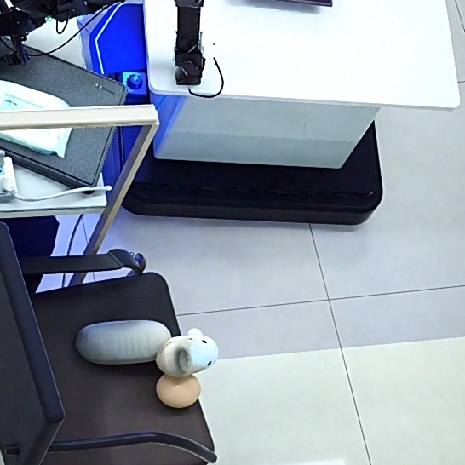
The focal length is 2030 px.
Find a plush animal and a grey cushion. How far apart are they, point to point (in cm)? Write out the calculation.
Plush animal: pixel (171, 353), depth ≈ 432.7 cm
Grey cushion: pixel (93, 347), depth ≈ 438.8 cm
Difference across the image ≈ 16.9 cm
Depth difference = 438.8 − 432.7 = 6.1 cm
Straight-line distance = √(difference across the image² + depth difference²) = √(16.9² + 6.1²) = 18.0 cm
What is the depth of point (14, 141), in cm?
427.2
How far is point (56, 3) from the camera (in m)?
4.22
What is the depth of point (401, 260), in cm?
525.1
